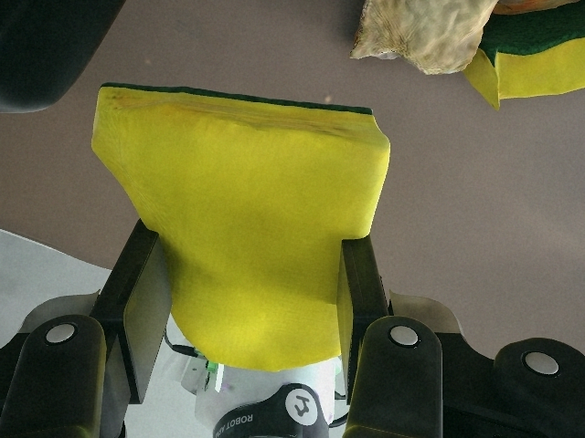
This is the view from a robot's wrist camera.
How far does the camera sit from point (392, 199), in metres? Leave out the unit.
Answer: 0.336
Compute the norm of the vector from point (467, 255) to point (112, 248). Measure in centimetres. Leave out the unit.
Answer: 25.4
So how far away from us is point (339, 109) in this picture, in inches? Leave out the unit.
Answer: 4.3
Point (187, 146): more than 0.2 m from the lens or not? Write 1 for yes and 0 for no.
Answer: 0
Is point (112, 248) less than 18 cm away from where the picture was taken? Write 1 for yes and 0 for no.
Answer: 0
